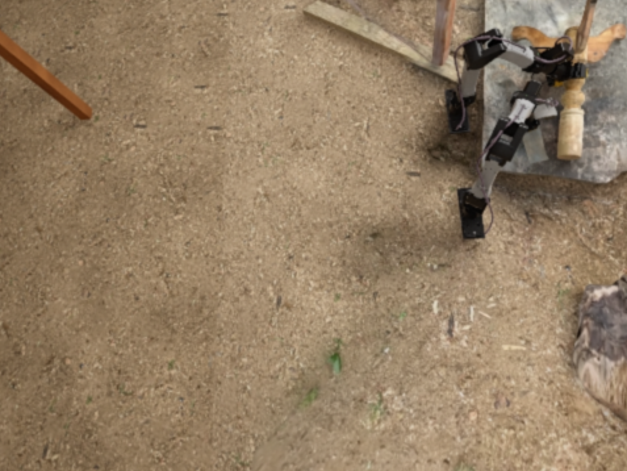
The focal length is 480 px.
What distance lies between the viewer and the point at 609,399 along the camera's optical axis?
1.750 metres

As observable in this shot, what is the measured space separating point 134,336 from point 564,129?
6.385ft

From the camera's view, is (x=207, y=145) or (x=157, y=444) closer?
(x=157, y=444)

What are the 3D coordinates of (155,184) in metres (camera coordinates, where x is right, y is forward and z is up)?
(-0.774, 2.272, 0.247)

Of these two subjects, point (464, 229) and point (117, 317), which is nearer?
point (464, 229)

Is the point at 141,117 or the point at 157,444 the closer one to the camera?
the point at 157,444

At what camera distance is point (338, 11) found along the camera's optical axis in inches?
90.68

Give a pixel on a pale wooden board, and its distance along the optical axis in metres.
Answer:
[342, 19], 2.287 metres

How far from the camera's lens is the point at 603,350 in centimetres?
173.1

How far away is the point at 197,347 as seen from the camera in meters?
2.020

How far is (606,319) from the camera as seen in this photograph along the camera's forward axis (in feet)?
5.674

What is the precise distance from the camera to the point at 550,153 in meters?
1.950

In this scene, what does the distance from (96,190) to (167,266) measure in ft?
1.938

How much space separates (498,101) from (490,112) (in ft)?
0.191

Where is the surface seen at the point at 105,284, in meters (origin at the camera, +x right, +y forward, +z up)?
(-0.970, 2.173, -0.228)

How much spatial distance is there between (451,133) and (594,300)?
0.816m

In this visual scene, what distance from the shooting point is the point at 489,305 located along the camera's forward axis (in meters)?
1.875

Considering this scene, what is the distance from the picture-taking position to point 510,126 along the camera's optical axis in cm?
158.9
